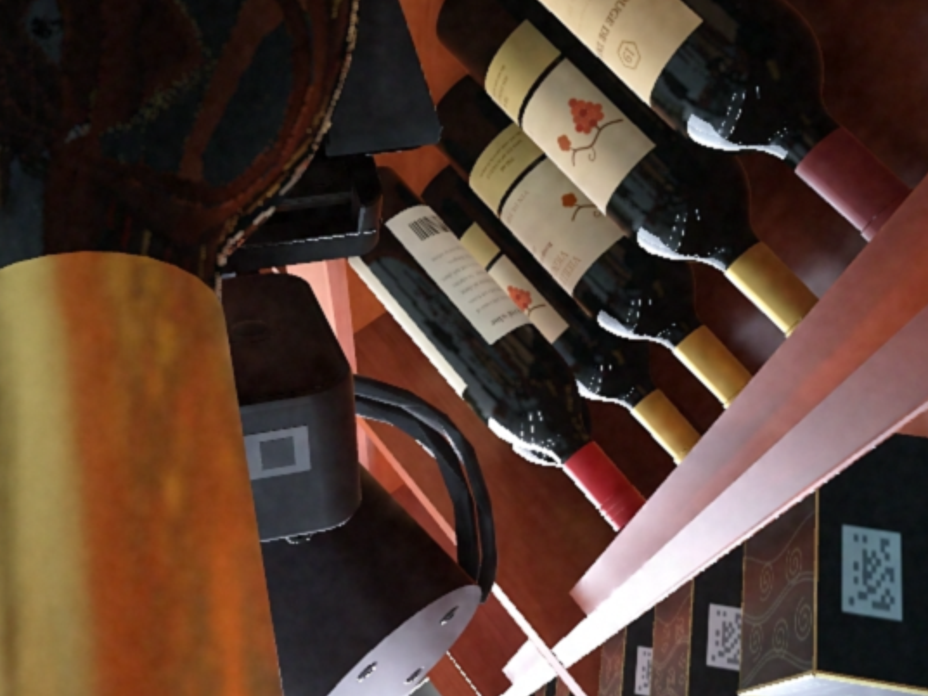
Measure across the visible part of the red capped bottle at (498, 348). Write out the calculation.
Physical size ≈ 7.0 cm
Edges: (453, 388), (531, 320)
Size in the image = √((531 - 453)² + (388 - 320)²) = 103 px
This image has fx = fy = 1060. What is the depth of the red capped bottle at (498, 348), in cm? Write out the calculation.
Depth = focal length · physical size / size in the image = 1060 · 7.0 / 103 = 72.0 cm
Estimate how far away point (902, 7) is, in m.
0.495
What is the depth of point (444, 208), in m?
0.825
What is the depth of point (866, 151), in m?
0.476
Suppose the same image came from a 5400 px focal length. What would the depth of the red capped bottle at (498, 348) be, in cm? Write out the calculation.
Depth = focal length · physical size / size in the image = 5400 · 7.0 / 103 = 367.0 cm
